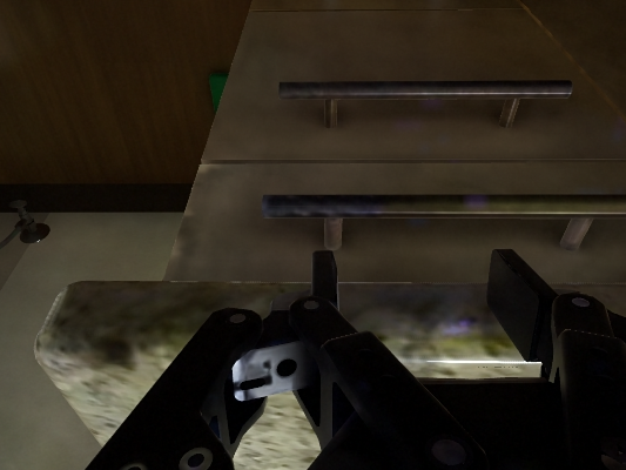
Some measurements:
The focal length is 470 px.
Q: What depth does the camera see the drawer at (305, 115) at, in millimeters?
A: 353 millimeters
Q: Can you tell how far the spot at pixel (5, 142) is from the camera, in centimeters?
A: 109.3 centimeters
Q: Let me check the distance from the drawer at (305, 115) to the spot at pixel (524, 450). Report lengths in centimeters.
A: 30.3 centimeters
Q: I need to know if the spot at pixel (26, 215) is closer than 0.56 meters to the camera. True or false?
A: false
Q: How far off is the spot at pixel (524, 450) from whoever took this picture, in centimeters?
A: 7.9 centimeters
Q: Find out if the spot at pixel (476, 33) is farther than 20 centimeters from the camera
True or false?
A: true
